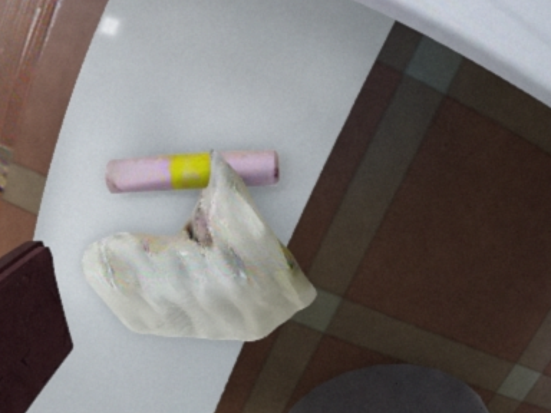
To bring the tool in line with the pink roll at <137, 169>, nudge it left.
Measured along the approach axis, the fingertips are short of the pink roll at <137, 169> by 30.5 centimetres.
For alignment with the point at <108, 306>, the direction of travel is left.
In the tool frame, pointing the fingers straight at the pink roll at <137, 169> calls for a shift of 15.0 centimetres to the left and 2.7 centimetres down.
